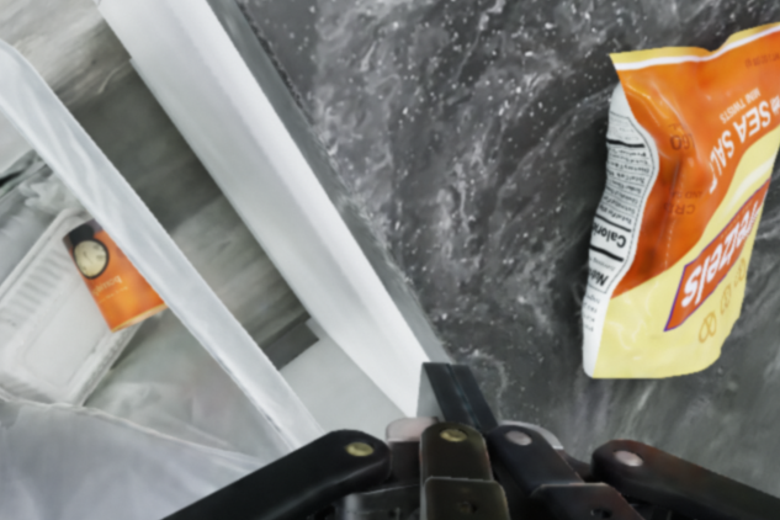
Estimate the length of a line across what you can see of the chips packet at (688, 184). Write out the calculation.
True size ≈ 12.6 cm
Opposite edges: (669, 377), (703, 49)
Apparent size = √((703 - 669)² + (377 - 49)²) = 330 px
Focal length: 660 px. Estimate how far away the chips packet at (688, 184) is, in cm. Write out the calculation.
Depth = focal length × true size / apparent size = 660 × 12.6 / 330 = 25.2 cm
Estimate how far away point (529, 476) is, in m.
0.111
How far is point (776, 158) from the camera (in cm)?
29.6
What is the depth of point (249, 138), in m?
0.486
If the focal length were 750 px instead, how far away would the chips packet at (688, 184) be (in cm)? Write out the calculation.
Depth = focal length × true size / apparent size = 750 × 12.6 / 330 = 28.6 cm
